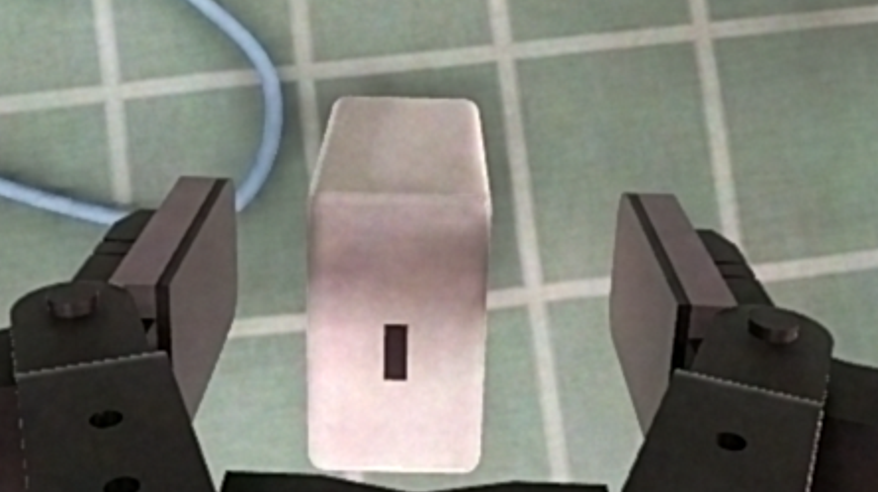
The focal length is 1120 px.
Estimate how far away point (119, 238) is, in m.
0.141
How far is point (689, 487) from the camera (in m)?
0.079
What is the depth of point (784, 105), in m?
0.218
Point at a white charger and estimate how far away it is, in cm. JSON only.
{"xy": [396, 289], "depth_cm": 15.5}
